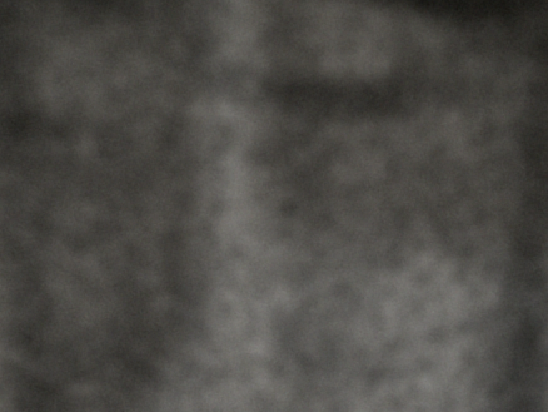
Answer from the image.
Question: Measure how far the surface at <164, 83> and the dark grey block at <298, 199> are from each other. Give it in inches.
Answer: The estimated distance from the dark grey block at <298, 199> to the surface at <164, 83> is 0.4 inches.

Question: What's the distance to the surface at <4, 361> from the camera position? Give it in inches.
Answer: From the viewpoint of this photo, the surface at <4, 361> is 3.0 inches away.

Question: The surface at <202, 212> from the surface at <431, 25>, distance? Give it in inches.
Answer: The distance separating the surface at <202, 212> and the surface at <431, 25> is roughly 0.8 inches.

